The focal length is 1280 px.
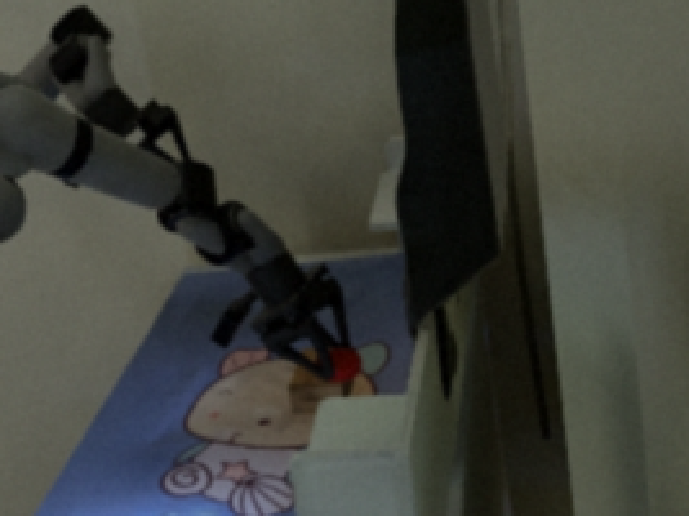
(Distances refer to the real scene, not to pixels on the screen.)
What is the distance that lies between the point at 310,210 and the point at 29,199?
444mm

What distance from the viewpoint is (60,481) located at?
4.611 feet

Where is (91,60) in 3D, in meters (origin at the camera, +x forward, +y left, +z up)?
(1.540, 0.309, 0.241)

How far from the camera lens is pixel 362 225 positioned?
188.2cm

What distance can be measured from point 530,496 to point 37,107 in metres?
1.162

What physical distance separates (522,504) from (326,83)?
74.1cm

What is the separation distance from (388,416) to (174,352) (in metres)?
0.518

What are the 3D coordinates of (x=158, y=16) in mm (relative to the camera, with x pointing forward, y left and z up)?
(1793, 264, 343)

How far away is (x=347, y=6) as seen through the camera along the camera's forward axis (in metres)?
1.743

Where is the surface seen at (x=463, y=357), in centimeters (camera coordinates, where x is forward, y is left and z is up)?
(149.7, -13.6, -11.4)

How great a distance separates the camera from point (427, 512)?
44.21 inches

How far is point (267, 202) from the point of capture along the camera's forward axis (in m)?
1.891

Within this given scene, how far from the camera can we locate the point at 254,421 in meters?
1.458

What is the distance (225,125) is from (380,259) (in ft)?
0.980

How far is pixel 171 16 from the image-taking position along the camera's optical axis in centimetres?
179.0

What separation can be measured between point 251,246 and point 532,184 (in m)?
0.594

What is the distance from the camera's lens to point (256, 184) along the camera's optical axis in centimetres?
188.1

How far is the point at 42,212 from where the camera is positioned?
196.2 cm
